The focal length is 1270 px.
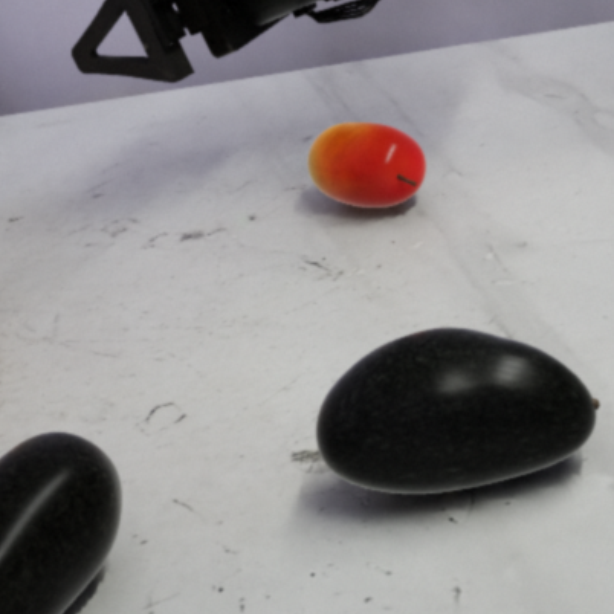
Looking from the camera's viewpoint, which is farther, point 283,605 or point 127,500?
point 127,500

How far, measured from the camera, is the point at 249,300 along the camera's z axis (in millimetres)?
629

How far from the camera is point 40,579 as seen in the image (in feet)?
1.305

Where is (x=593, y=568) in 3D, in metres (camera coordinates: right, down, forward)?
(0.086, 0.079, 0.384)

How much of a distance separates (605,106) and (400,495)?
1.340 ft

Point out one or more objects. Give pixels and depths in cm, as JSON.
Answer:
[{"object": "red orange fake fruit", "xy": [344, 171], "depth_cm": 68.1}]

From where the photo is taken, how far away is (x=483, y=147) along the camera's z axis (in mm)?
755

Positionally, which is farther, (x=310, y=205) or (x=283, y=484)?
(x=310, y=205)

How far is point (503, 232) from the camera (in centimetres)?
63.1

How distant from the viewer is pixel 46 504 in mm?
409

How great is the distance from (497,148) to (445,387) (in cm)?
36.2

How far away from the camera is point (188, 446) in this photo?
511mm

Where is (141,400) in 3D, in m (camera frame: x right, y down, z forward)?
(-0.072, 0.040, 0.557)

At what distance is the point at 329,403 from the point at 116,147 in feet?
1.833

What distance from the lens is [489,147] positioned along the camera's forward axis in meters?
0.753

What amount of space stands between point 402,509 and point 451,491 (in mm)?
18

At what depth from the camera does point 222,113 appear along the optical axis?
965mm

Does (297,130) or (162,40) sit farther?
(297,130)
